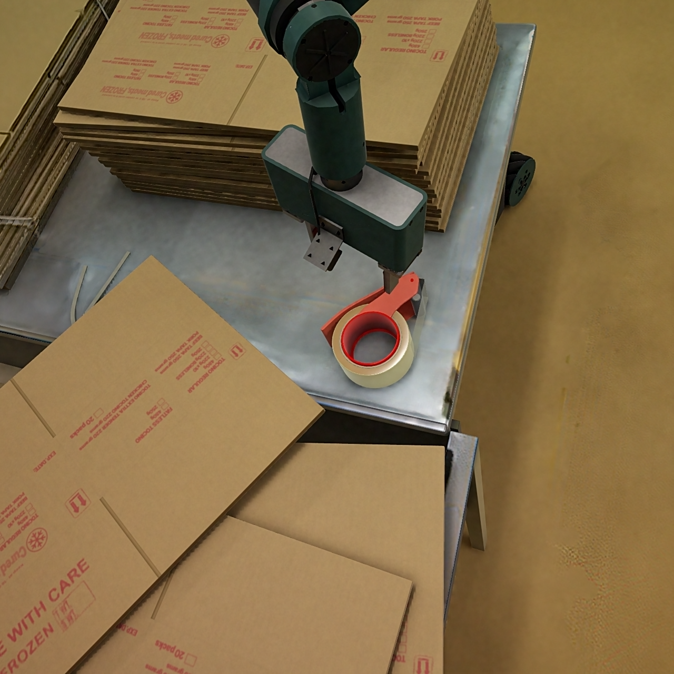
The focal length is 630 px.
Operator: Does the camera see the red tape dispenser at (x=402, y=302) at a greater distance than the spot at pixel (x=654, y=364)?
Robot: no
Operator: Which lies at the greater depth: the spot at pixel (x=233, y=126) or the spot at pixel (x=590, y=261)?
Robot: the spot at pixel (x=590, y=261)
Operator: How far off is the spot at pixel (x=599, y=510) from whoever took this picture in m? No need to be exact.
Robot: ~1.4 m
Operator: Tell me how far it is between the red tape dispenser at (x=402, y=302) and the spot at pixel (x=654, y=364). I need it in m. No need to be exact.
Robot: ~1.0 m
